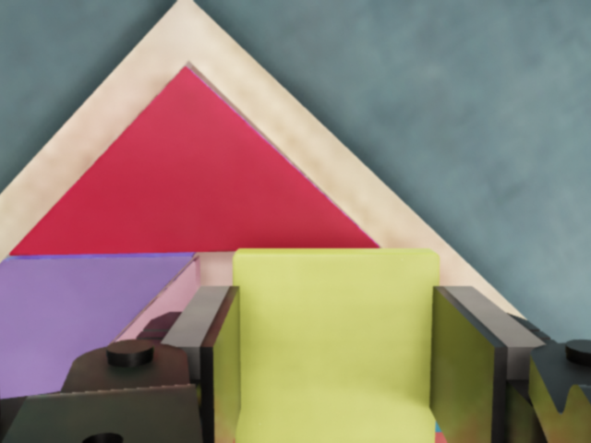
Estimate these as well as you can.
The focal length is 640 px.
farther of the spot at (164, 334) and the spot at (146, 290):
the spot at (146, 290)
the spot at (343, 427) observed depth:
4.4 in
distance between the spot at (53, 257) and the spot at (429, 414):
2.9 in
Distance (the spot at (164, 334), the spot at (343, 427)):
1.5 in
